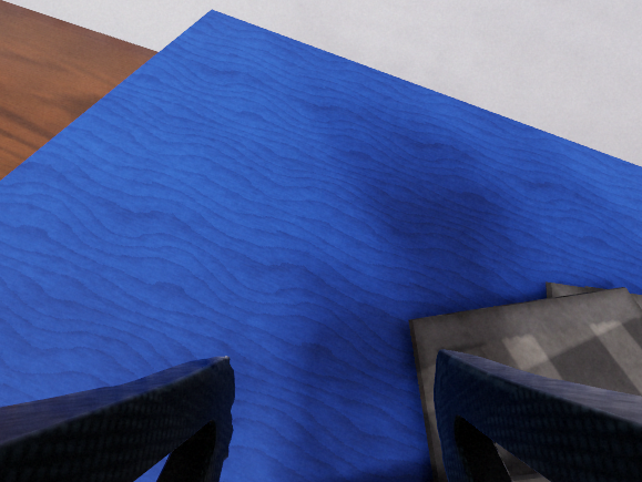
is point x=297, y=136 further away than 44 cm from cam
Return JSON.
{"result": false}
Tell me the distance from the camera to point x=572, y=355. (Unit: cm) Return JSON.
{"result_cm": 14.7}
What's the 3D distance point x=18, y=200 to point x=343, y=387? (Unit: cm) Return JSON.
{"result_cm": 15.9}
Determine the distance from point x=140, y=21 to point x=200, y=99. (Unit: cm) Return JSON.
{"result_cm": 24.5}
Does point x=343, y=387 or point x=18, y=200 sit farther from the camera? Return JSON.
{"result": "point x=18, y=200"}
Could you estimate how far point x=279, y=335 is from the camera? (Unit: cm) Return JSON.
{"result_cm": 14.9}
Check: point x=140, y=21 nearer than 70 cm to camera? Return JSON.
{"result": true}
Find the depth of point x=200, y=99. (Unit: cm) Return JSON.
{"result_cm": 21.5}
